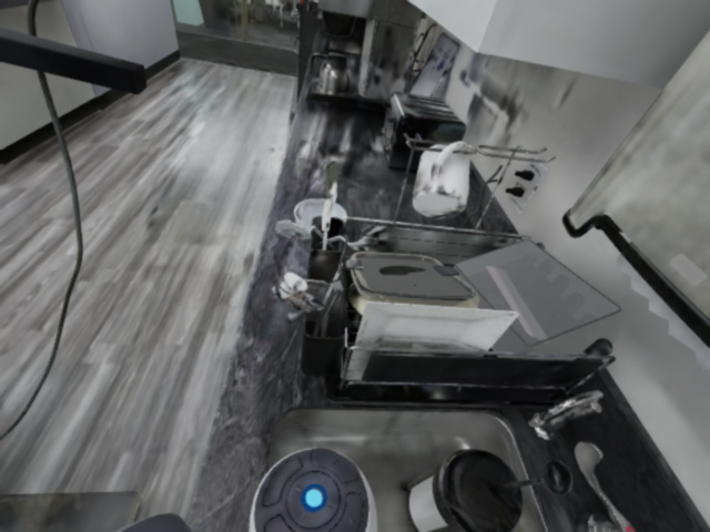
Q1. Determine whether the black dish rack located at x=449, y=371 is positioned farther from the camera than the spot at x=495, y=244.
a. No
b. Yes
A1. a. No

Q2. Give the depth of the spot at x=244, y=470 relative to the camera.
a. 42.2 cm
b. 78.9 cm
A2. a. 42.2 cm

Q3. Work out how far the spot at x=469, y=36 is from the camera's viewpoint.
a. 13.6 cm
b. 22.4 cm
c. 36.9 cm
d. 8.3 cm
A3. c. 36.9 cm

Q4. So which is further, the spot at x=427, y=391 or the spot at x=189, y=395?
a. the spot at x=427, y=391
b. the spot at x=189, y=395
A4. b. the spot at x=189, y=395

Q5. please estimate depth for the spot at x=507, y=498
a. 291.4 cm
b. 38.1 cm
c. 147.9 cm
d. 75.0 cm
A5. b. 38.1 cm

Q6. Estimate how far from the lens the spot at x=340, y=408 is.
a. 50.6 cm
b. 23.4 cm
A6. a. 50.6 cm

